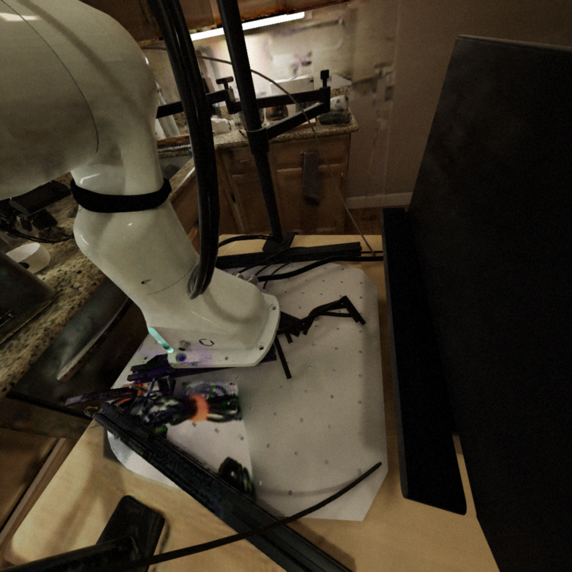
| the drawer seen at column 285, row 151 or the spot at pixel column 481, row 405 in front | The spot at pixel column 481, row 405. |
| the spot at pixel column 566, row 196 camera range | 9.6 cm. |
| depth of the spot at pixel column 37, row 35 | 14.8 cm. |
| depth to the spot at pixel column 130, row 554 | 25.4 cm. |
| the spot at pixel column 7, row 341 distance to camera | 50.0 cm. |
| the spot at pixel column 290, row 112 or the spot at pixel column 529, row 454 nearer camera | The spot at pixel column 529, row 454. |
